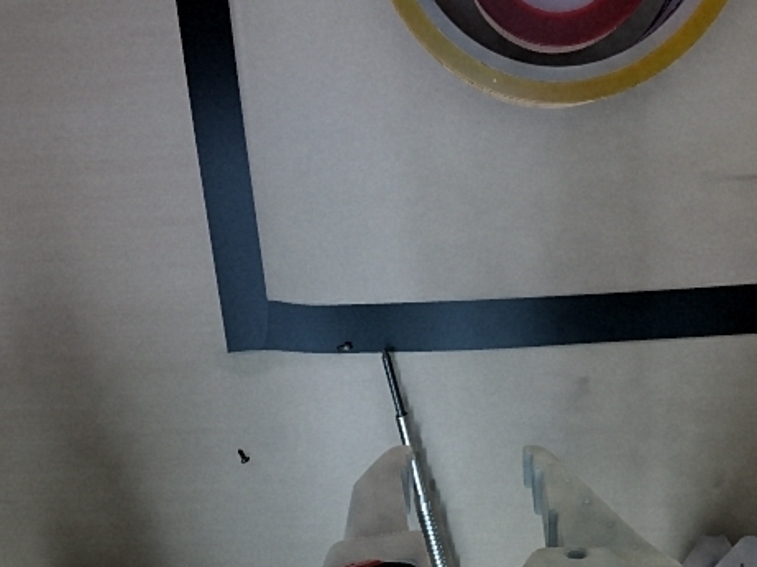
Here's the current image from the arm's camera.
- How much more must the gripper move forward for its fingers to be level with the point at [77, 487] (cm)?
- approximately 5.4 centimeters
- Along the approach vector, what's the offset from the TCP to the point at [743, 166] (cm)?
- approximately 5.4 centimeters
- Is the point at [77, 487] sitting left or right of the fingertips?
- left
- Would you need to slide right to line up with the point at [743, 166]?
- yes
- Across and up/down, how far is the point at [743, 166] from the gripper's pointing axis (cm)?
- right by 8.9 centimeters, up by 7.2 centimeters
